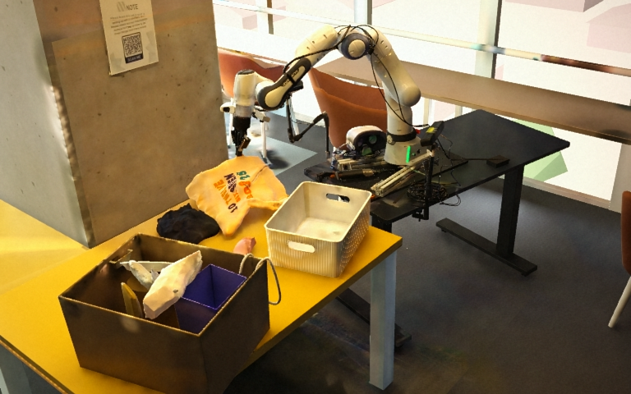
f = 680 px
estimated width of the white plastic bag at (x=173, y=287) (meters):
0.08
length (the white plastic bag at (x=173, y=287)) (meters):
0.23
depth to the plastic packaging at (x=141, y=272) (meters):
1.94
the white plastic bag at (x=173, y=287) z distance from camera (meters):
1.85
